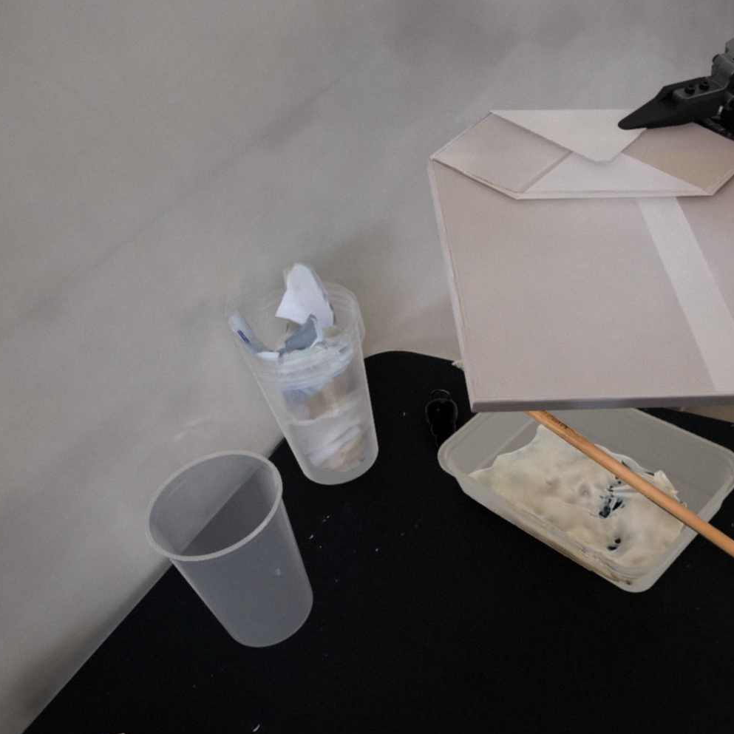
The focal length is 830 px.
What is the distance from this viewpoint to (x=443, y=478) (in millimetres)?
613

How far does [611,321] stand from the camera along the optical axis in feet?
1.17

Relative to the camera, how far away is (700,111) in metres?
0.45

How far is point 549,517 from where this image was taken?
1.797 ft

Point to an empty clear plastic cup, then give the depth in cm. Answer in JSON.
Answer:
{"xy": [224, 500], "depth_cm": 53.7}

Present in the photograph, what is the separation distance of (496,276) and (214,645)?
0.32 metres

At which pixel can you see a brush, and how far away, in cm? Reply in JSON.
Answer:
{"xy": [573, 437], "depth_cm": 55.4}

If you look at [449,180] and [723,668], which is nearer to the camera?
[449,180]

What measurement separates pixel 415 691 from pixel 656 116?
0.35 m

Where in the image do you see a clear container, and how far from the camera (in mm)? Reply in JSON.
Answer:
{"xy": [338, 404], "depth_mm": 577}

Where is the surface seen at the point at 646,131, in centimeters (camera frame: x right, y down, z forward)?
(15.0, -12.7, 44.7)

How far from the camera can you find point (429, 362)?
0.72 m

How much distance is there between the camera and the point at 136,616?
0.58m

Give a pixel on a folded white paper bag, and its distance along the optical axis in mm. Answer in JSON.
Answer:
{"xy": [542, 202], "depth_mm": 407}

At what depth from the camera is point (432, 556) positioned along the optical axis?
560 millimetres

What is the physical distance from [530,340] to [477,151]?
0.432ft

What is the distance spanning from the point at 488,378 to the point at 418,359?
396mm

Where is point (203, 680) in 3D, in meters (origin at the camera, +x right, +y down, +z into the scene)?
(-0.103, 0.198, 0.526)

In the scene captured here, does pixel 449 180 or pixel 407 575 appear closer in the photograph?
pixel 449 180

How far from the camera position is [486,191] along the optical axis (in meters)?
0.41

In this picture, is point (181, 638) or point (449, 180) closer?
point (449, 180)

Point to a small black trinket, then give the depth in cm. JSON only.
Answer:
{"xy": [445, 409], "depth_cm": 64.4}
